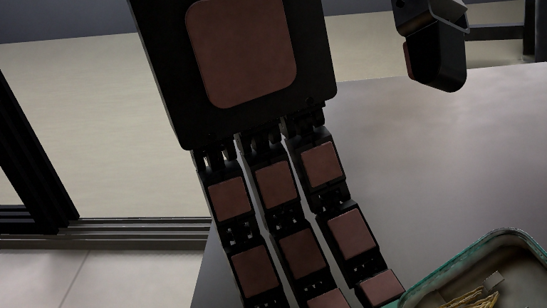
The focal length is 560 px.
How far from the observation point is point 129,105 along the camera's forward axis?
215.7 centimetres

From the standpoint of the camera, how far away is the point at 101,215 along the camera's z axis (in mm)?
1690

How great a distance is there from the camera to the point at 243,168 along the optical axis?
0.586m

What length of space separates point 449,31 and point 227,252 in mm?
204

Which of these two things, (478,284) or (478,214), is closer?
(478,284)

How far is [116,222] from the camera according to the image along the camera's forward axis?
1609 mm

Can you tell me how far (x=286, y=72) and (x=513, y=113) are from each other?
1.102 ft

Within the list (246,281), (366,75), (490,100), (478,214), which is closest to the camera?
(246,281)

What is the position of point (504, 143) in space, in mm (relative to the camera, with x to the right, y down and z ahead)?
(224, -10, 548)

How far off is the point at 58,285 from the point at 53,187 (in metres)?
0.266

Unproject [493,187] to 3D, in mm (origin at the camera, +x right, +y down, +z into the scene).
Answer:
(197, 30, 506)

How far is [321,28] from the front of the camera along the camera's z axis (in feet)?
1.126

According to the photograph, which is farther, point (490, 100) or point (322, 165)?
point (490, 100)

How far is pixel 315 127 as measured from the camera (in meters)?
0.403

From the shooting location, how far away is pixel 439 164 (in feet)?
1.774

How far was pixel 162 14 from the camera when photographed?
1.012ft

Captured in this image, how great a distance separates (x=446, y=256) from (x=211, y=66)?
0.255 metres

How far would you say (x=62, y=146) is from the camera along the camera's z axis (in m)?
2.018

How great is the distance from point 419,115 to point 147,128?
153.4 cm

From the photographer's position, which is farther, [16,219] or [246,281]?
[16,219]

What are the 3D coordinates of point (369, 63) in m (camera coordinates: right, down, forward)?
(0.356, -0.338, 2.099)

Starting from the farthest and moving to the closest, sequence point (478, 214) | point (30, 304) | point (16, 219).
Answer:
point (16, 219)
point (30, 304)
point (478, 214)

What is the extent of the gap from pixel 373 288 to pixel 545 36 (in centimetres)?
141.1
